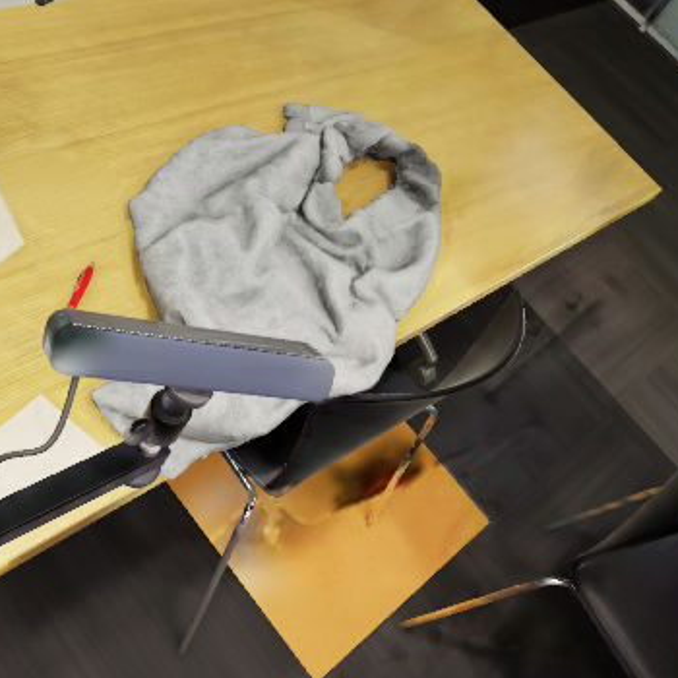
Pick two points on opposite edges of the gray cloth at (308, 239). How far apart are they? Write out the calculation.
Actual size ≈ 41.8 cm
Edge pixels: (157, 169), (421, 292)
Apparent size = √((421 − 157)² + (292 − 169)²) = 291 px
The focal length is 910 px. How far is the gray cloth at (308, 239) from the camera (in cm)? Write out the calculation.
Depth = focal length × actual size / apparent size = 910 × 41.8 / 291 = 130.7 cm
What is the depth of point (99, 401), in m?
1.037
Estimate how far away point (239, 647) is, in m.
1.754
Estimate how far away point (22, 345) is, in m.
1.056
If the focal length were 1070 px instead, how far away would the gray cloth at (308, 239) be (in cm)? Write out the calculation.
Depth = focal length × actual size / apparent size = 1070 × 41.8 / 291 = 153.7 cm
